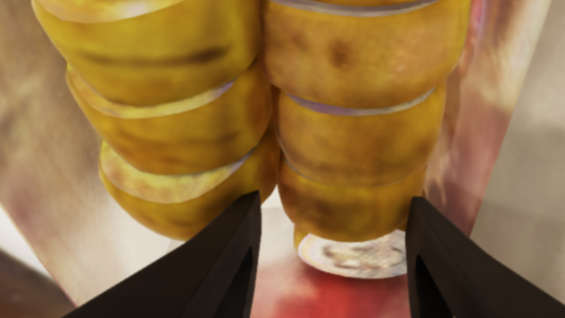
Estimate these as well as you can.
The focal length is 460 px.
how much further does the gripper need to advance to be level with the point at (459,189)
Around 0.7 cm forward.
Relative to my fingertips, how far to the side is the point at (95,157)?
My estimate is 6.4 cm to the left.
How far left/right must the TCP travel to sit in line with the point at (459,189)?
For the point at (459,189): 3.3 cm to the right.
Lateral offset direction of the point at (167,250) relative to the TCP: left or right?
That's left.
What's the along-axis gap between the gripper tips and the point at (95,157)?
The point at (95,157) is 0.8 cm ahead.
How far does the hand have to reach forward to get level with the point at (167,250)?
About 2.0 cm, forward only.
